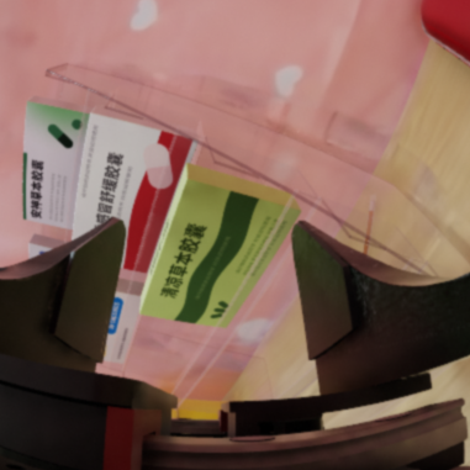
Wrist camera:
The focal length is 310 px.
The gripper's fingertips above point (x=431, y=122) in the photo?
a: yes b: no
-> b
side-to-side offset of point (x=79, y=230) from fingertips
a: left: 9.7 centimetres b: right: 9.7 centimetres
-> a
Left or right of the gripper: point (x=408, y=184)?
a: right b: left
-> a
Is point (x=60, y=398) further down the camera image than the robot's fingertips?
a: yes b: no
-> a
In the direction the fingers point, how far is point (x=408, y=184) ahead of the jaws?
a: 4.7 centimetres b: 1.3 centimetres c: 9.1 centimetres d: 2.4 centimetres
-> c
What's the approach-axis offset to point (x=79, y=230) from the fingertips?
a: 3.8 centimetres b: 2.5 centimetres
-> a
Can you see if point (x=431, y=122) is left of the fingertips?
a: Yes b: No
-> b
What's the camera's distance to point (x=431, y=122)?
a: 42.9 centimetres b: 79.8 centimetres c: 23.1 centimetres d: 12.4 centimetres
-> c
